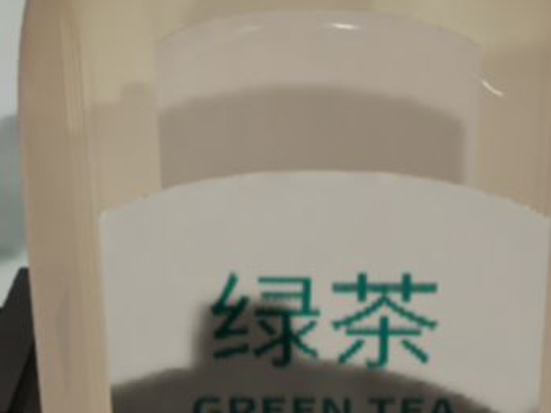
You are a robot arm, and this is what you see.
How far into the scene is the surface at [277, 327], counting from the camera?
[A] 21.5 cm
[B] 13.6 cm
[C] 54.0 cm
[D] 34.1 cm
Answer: B
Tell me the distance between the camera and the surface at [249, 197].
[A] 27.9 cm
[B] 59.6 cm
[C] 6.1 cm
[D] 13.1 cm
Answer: D
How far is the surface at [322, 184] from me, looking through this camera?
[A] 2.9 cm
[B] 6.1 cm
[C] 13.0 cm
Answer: C
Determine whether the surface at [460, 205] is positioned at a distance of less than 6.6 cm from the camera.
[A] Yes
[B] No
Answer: B
